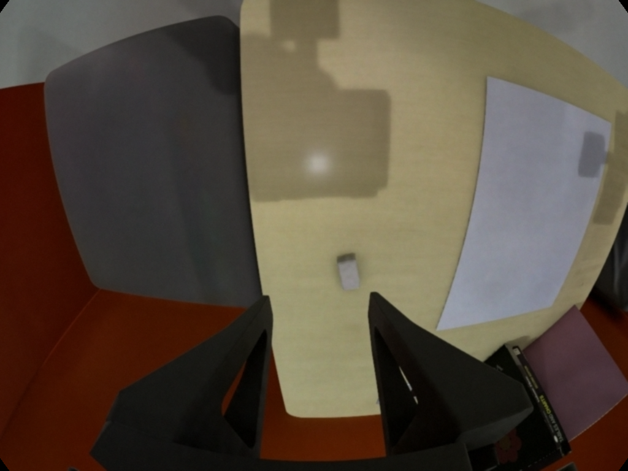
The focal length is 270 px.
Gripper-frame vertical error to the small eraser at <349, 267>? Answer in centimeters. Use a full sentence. The gripper's vertical error to the small eraser at <349, 267>, expressed in its own frame, is 5.3 cm down.
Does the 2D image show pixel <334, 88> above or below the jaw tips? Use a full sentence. In the 2D image, pixel <334, 88> is above the jaw tips.
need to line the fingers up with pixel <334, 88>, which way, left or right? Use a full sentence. Relative to the gripper, pixel <334, 88> is on the right.
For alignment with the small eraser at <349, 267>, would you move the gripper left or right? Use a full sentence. In this image, the small eraser at <349, 267> sits on the gripper's right.
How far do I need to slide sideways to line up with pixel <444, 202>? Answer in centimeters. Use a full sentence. To be in line with pixel <444, 202>, the fingertips should slide 11.0 cm to the right.
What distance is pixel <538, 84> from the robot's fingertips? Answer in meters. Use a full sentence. Distance from the claw tips to pixel <538, 84> is estimated at 0.267 m.
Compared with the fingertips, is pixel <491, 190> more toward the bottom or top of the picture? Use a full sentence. Pixel <491, 190> is closer to the top edge than the fingertips.
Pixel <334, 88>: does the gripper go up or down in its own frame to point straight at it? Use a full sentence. In the gripper's own frame, pointing straight at pixel <334, 88> requires the gripper to move up.
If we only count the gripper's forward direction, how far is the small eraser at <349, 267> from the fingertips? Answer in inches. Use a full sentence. Along the gripper's pointing direction, the small eraser at <349, 267> lies ahead of the fingertips by 4.2 in.
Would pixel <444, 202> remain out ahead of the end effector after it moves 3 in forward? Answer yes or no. Yes
